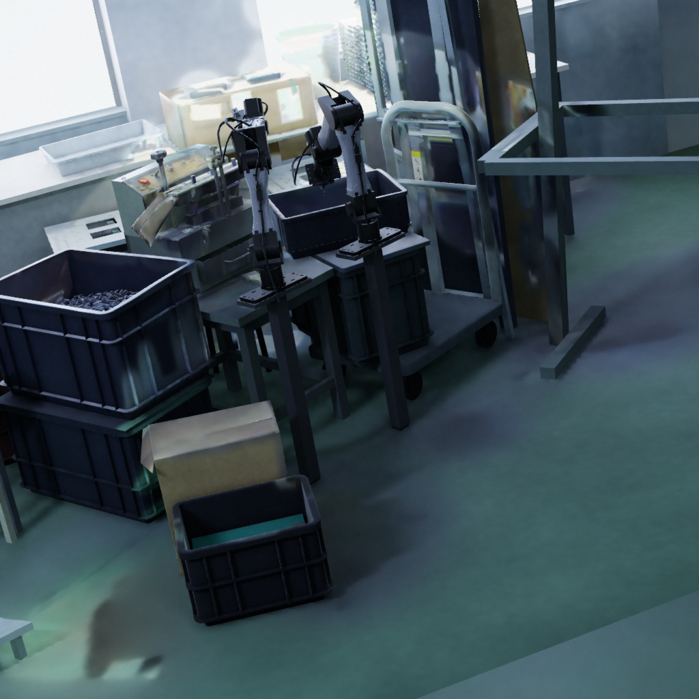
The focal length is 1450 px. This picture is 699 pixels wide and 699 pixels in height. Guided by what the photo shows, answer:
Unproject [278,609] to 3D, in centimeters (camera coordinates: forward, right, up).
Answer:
(364.6, -17.7, -65.2)

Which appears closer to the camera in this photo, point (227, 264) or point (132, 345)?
point (132, 345)

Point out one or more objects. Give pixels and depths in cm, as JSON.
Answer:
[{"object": "grey cart", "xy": [461, 317], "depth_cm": 480.2}, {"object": "tan chute", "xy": [151, 220], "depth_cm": 427.5}, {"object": "white tray", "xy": [89, 145], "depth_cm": 526.8}, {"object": "black crate", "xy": [261, 581], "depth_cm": 359.5}, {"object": "large dark blue bin", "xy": [138, 336], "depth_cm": 401.9}]

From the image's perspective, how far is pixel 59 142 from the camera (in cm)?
522.9

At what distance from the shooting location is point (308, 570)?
360.6 cm

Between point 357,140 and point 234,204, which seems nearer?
point 357,140

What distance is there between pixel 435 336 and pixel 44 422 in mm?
1279

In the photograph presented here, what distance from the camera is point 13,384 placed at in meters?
4.32

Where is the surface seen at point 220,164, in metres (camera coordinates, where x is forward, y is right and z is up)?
(4.375, -0.387, 0.558)

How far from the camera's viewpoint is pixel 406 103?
4.77 metres

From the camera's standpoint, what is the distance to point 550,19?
435.7 centimetres

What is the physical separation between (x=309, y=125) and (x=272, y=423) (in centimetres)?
169.7

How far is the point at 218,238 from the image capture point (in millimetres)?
4411

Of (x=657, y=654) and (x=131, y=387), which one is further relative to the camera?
(x=131, y=387)

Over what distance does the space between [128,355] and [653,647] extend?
1623 mm

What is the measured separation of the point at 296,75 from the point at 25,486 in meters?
1.76

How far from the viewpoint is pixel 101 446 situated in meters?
4.12

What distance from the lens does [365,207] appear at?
4.18m
